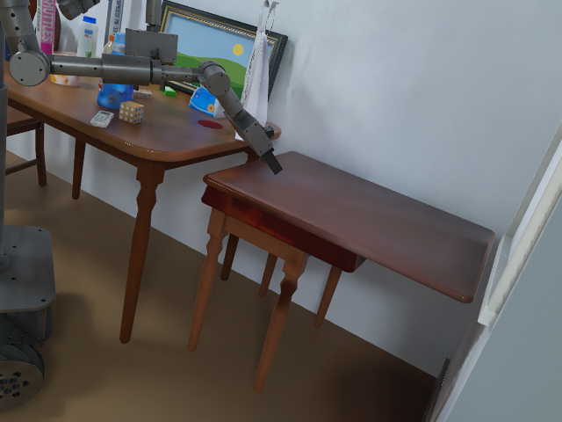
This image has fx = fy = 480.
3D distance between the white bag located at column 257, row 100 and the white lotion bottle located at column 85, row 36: 0.97 m
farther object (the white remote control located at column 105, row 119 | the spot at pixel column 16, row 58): The white remote control located at column 105, row 119
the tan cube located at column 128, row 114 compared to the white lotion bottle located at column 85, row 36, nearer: The tan cube
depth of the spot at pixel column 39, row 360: 1.37 m
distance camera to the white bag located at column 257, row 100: 1.65 m
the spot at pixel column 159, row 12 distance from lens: 1.41 m
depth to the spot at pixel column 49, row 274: 1.51 m
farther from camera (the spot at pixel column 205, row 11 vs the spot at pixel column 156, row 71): The spot at pixel column 205, row 11
